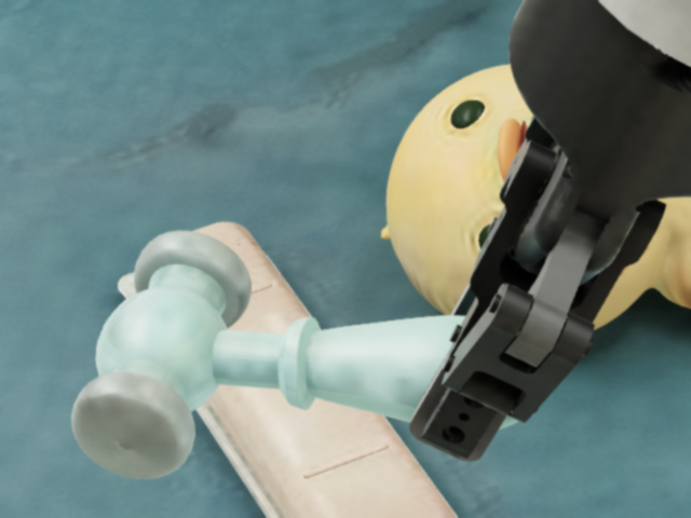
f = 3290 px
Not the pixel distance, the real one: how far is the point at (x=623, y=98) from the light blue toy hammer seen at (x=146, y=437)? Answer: 191 millimeters
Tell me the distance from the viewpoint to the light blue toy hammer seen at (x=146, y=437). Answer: 917 millimeters
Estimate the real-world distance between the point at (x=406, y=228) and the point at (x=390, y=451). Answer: 90 millimeters
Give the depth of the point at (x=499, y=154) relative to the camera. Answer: 1077 millimeters
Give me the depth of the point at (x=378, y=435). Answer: 1070 millimeters
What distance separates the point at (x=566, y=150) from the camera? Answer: 818 millimeters
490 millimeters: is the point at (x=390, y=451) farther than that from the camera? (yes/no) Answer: yes
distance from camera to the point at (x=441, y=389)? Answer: 900 millimeters
